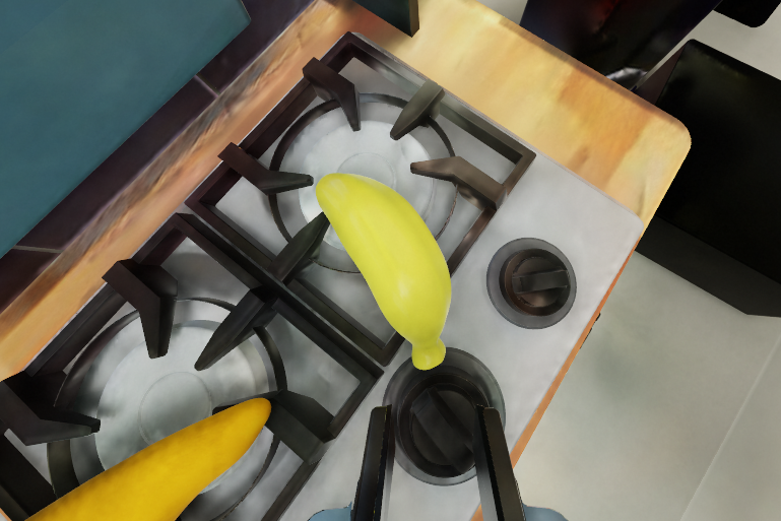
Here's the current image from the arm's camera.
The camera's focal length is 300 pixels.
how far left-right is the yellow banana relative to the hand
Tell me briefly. Probably 0.006 m to the left.
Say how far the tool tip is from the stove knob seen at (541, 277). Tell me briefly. The fingertips are 0.077 m from the stove knob seen at (541, 277).
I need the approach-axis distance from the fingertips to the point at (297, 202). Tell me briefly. Around 0.089 m forward.
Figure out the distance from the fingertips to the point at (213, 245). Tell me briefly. It's 0.135 m.
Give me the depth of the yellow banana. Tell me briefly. I'd say 0.109 m.
